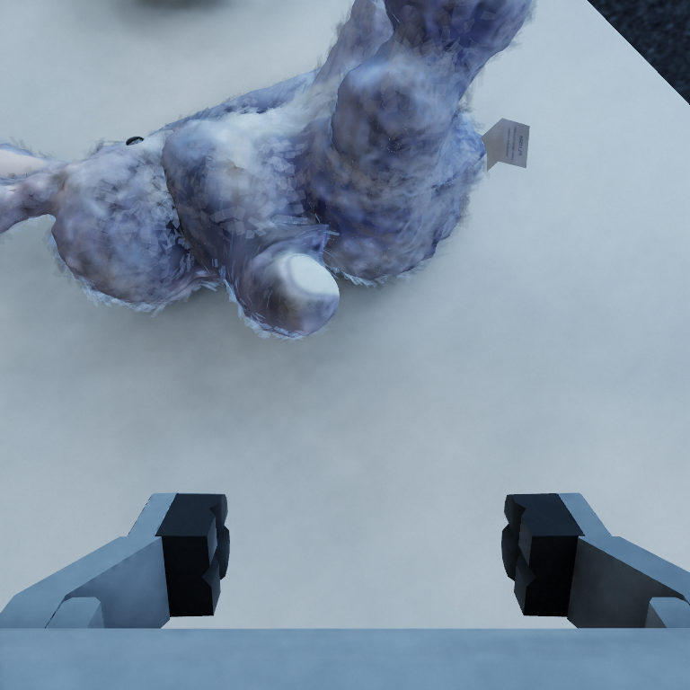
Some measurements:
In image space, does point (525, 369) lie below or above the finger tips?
above
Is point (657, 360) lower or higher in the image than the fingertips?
higher
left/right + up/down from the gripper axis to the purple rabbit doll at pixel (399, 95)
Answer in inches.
0.7 to the right and 3.9 up
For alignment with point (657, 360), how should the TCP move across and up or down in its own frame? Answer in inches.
6.7 to the right and 1.3 down
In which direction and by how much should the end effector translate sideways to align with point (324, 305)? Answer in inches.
0.5 to the left
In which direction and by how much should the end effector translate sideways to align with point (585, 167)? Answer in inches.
5.5 to the right
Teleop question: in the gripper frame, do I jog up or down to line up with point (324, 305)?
up
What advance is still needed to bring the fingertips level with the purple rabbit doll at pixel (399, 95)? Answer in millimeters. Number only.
137
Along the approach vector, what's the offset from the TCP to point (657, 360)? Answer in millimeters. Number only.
201
